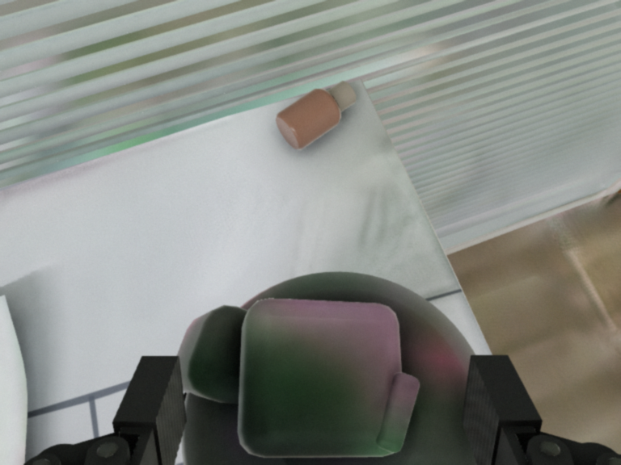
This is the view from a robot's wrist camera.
[request] Estimate depth: the surface at [141, 209].
1) 18.0 cm 2) 4.2 cm 3) 8.7 cm 4) 37.6 cm
[reply] 4
[request] I want to know how far the small reddish-brown bottle located at [300, 127] is from the camera.
1) 36.8 cm 2) 107.2 cm 3) 183.1 cm 4) 62.8 cm
[reply] 1
[request] Quick one: the surface at [154, 436] nearer the lens than the surface at [23, 386]?
1) No 2) Yes
[reply] 2
[request] Straight-line distance, the small reddish-brown bottle located at [300, 127] to the surface at [141, 209]?
1) 5.3 cm 2) 8.0 cm 3) 3.5 cm 4) 12.0 cm
[reply] 4
